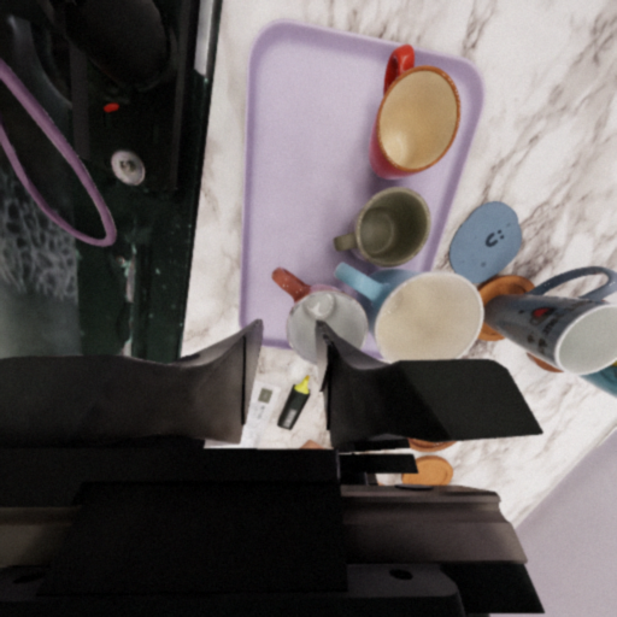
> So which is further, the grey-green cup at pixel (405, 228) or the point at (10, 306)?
The point at (10, 306), I'd say.
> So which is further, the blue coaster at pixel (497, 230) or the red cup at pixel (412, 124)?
The blue coaster, I'd say.
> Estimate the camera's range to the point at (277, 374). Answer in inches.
The depth is 11 in.
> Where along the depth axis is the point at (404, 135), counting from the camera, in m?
Roughly 0.19 m.
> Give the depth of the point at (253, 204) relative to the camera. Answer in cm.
Close to 21 cm.
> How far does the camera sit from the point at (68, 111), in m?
Looks like 0.18 m.
